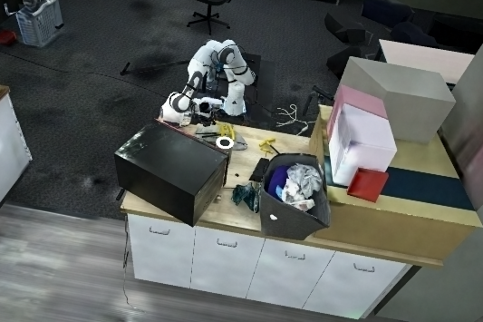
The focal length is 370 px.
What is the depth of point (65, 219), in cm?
281.6
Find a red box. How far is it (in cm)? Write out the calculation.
Pixel: (366, 186)
Opposite edges: (353, 176), (381, 190)
Span in the image = sqrt((381 - 353)^2 + (190 - 176)^2) = 31 px
True span ≈ 14.4 cm
Depth = focal length * true span / span in the image = 370 * 14.4 / 31 = 171.9 cm
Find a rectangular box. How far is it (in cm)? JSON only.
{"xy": [370, 112], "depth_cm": 172.7}
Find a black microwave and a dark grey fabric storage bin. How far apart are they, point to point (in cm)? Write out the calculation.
Black microwave: pixel (167, 183), depth ≈ 174.4 cm
Dark grey fabric storage bin: pixel (294, 217), depth ≈ 170.4 cm
Gap in the image plane ≈ 61.4 cm
Depth gap = 174.4 - 170.4 = 4.0 cm
Total distance = sqrt(gap in the image plane^2 + depth gap^2) = sqrt(61.4^2 + 4.0^2) = 61.5 cm
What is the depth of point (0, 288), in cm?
238.9
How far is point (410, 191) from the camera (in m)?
1.755
